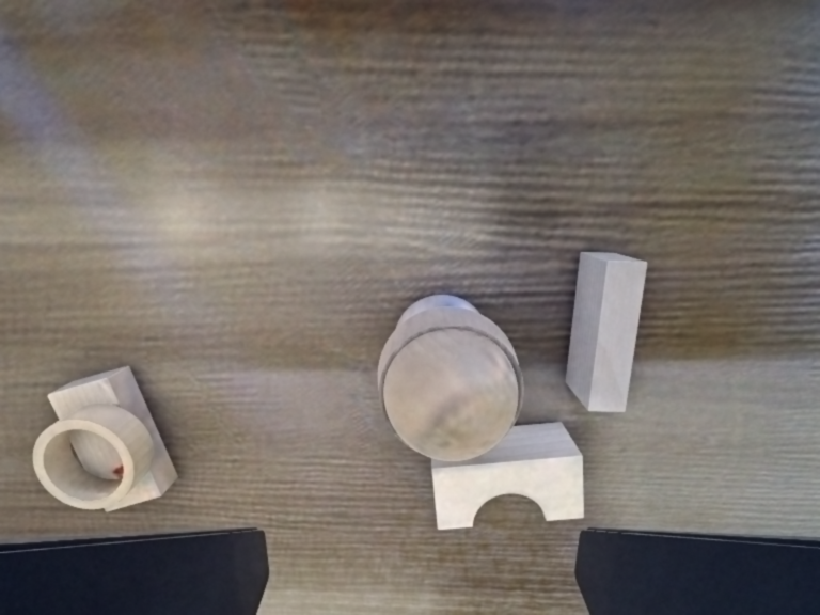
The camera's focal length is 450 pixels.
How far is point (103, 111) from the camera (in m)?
0.183
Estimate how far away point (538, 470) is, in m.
0.184
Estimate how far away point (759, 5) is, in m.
0.172
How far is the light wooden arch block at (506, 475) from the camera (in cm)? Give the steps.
Actual size ≈ 6.1 cm
Opposite edges: (432, 481), (582, 469)
Size in pixels = sqrt((582 - 432)^2 + (481 - 469)^2) = 150 px
Depth = focal length * actual size / size in pixels = 450 * 6.1 / 150 = 18.3 cm
